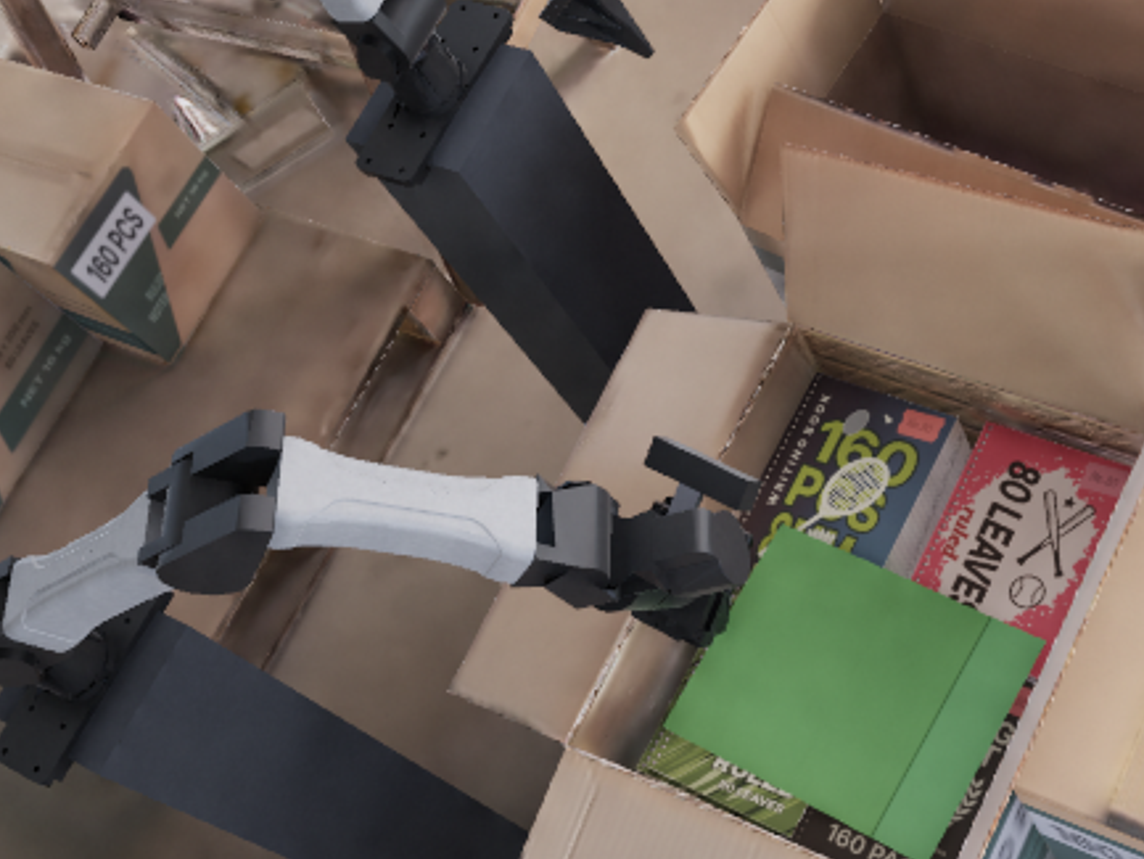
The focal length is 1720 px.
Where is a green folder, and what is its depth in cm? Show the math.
Location: (886, 704)
Opposite edges: (795, 795), (910, 579)
Apparent span = √((910 − 795)² + (795 − 579)²) = 245 px
Actual span ≈ 20.6 cm
Distance = focal length × actual span ÷ apparent span = 1720 × 20.6 ÷ 245 = 144.6 cm
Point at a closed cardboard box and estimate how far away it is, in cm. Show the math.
Location: (67, 207)
Opposite edges: (13, 271), (121, 92)
Apparent span = √((121 − 13)² + (271 − 92)²) = 209 px
Actual span ≈ 28.9 cm
Distance = focal length × actual span ÷ apparent span = 1720 × 28.9 ÷ 209 = 237.8 cm
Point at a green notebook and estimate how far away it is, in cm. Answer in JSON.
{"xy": [677, 754], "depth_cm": 145.8}
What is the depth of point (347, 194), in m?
2.758
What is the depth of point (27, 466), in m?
2.536
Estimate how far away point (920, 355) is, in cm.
146.3
